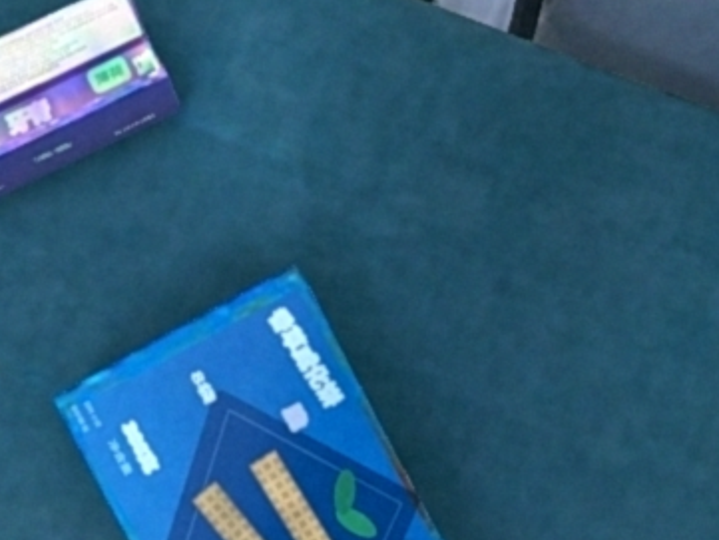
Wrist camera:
Camera-to-pixel x=349, y=475 range in centimetres? Just the number.
=> 32.9
What depth does the camera see pixel x=8, y=184 at in centimetres? Just the number.
=> 36.2
how far away is the blue cookie box @ x=241, y=511 from the camera in this shot
In centimetres, please. Just the number.
=> 32.4
camera to pixel x=114, y=419 distance pls
In centimetres, please. Just the number.
=> 32.1
Pixel x=8, y=184 to the blue cookie box @ x=241, y=511, how far in centimetres? Just the number.
=> 15.8
What's the z-distance of pixel x=265, y=509 from the camera in centimetres? Just the number.
=> 32.5
Work out how far pixel x=156, y=84 is from the camera's viewpoint. In centimetres, please. Just the number.
=> 33.2
Estimate the camera's range to pixel x=10, y=158. In centimetres, please. Just the number.
=> 32.9
